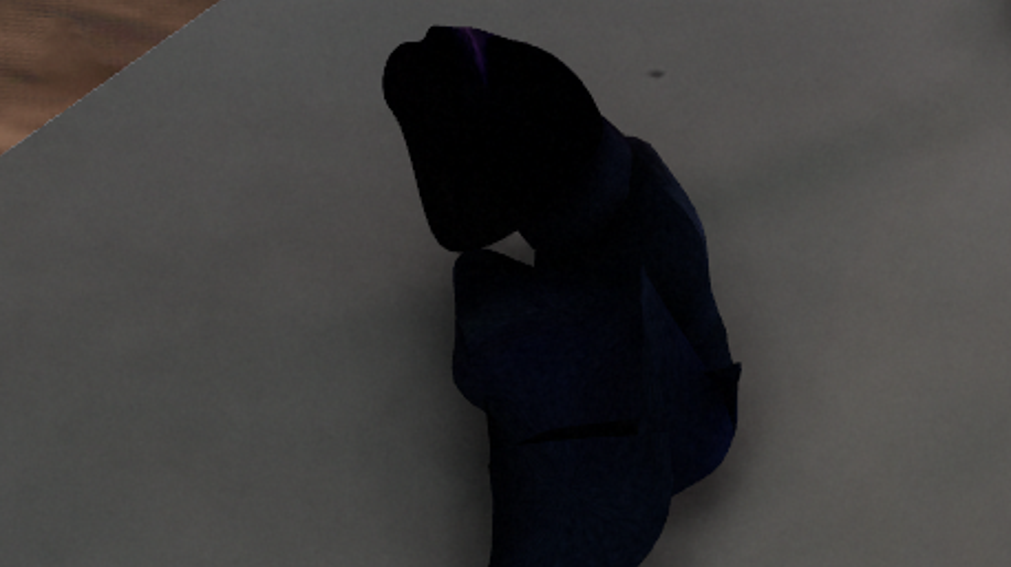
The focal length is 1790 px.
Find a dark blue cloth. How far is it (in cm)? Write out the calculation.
Location: (608, 336)
Opposite edges: (452, 350), (716, 310)
Span in the image = sqrt((716 - 452)^2 + (350 - 310)^2) = 267 px
Physical span ≈ 6.6 cm
Distance = focal length * physical span / span in the image = 1790 * 6.6 / 267 = 44.2 cm
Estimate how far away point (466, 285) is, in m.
0.472
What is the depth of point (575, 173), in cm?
43.8
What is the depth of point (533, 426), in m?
0.400
